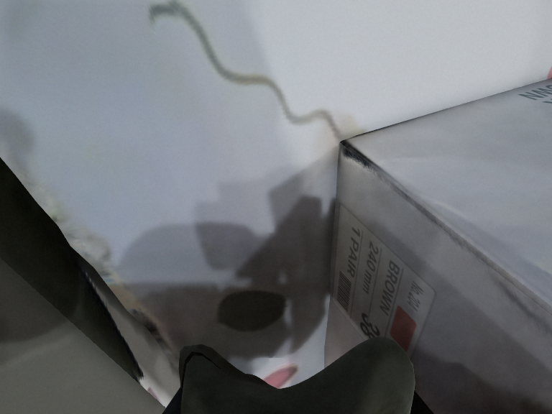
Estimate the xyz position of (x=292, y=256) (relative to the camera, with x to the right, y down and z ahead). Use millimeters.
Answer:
(7, 21, 133)

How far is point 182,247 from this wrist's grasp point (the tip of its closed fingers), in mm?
62

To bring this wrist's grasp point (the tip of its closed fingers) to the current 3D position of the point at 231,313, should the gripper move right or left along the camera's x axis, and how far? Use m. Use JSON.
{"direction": "left", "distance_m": 0.025}

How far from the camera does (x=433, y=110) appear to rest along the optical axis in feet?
0.399

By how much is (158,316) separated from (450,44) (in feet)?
0.510

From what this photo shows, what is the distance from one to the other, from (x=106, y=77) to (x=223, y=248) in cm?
6.4

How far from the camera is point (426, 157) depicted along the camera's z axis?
9.9 centimetres

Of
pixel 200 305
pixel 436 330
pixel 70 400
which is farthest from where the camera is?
pixel 70 400

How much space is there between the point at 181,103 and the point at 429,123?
8.7 cm

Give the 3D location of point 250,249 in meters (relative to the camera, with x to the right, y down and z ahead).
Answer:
(-0.010, 0.016, 0.121)

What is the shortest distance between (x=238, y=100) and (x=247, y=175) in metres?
0.024

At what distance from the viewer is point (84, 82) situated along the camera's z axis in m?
0.084

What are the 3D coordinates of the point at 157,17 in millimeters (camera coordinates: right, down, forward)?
(-26, -42, 70)

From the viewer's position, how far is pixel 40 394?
16.6 cm

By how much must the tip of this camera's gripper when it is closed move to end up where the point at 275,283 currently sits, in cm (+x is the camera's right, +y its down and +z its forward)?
(-0.5, -2.9, 2.8)

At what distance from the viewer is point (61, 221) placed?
0.371 feet

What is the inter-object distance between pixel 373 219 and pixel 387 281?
24mm

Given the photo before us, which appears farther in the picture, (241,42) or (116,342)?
(116,342)

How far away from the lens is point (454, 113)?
0.395 feet

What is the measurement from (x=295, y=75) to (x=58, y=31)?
0.059 metres

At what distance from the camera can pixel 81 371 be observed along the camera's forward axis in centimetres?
16.9

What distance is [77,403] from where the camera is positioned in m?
0.183

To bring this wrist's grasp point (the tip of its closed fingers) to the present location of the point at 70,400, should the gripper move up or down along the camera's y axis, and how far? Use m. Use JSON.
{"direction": "down", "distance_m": 0.046}

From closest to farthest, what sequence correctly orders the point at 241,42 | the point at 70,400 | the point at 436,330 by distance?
the point at 241,42 → the point at 436,330 → the point at 70,400

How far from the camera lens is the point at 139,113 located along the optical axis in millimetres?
86

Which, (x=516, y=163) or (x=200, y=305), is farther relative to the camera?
(x=200, y=305)

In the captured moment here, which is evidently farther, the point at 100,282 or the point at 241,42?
the point at 100,282
